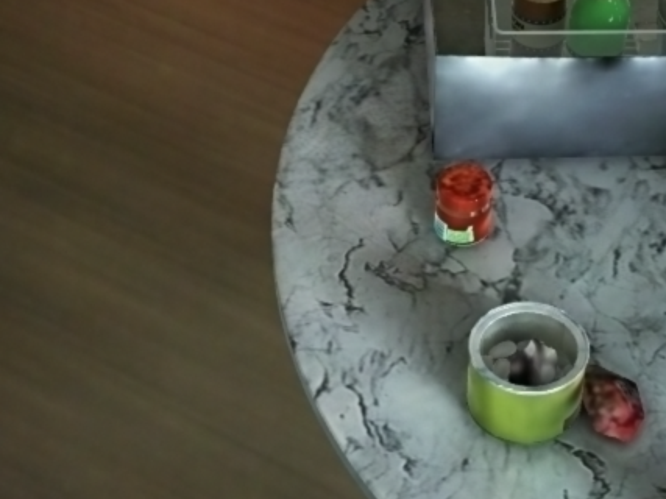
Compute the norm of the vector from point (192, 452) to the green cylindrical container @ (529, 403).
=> My estimate is 1.02 m.
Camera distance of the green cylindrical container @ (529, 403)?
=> Roughly 1.23 m from the viewpoint.
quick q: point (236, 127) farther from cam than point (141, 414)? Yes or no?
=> Yes.
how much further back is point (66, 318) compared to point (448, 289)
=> Point (66, 318) sits 0.98 m further back.
